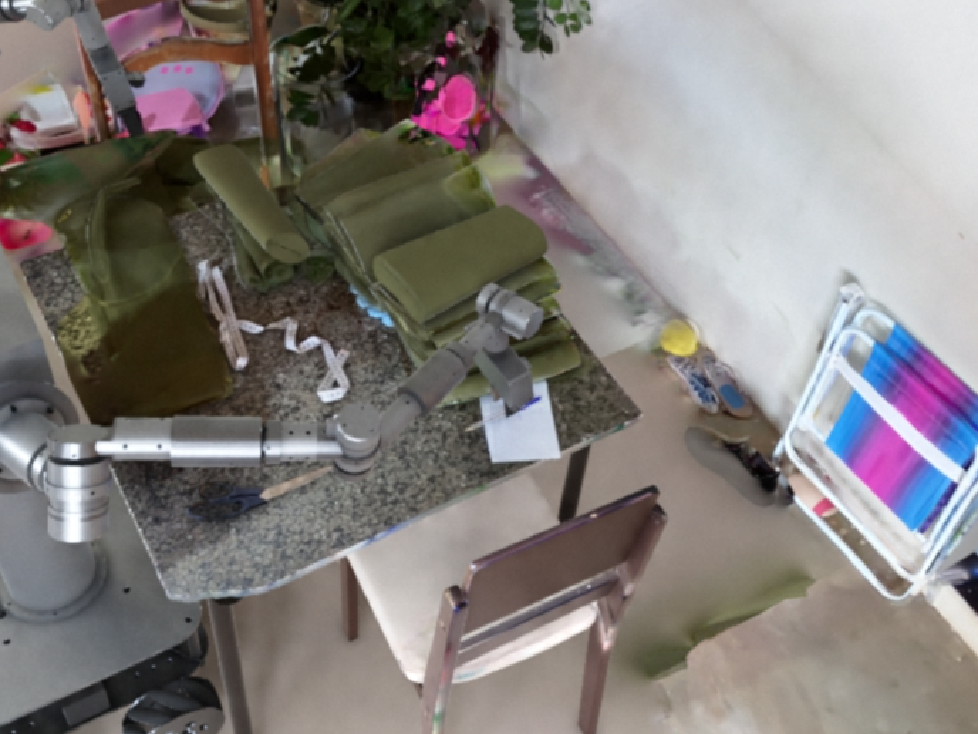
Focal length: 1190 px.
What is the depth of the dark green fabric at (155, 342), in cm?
203.9
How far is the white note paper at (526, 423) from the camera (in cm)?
222.0
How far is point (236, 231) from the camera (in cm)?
237.6
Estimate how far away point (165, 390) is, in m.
2.104
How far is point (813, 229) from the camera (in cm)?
279.8
